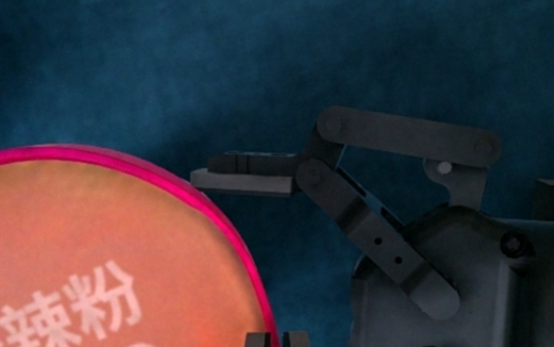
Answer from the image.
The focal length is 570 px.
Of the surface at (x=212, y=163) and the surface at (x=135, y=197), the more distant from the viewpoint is the surface at (x=212, y=163).
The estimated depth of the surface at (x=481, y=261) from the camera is 0.18 meters.
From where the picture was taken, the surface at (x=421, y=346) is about 0.19 meters away.
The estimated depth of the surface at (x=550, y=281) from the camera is 0.17 meters.
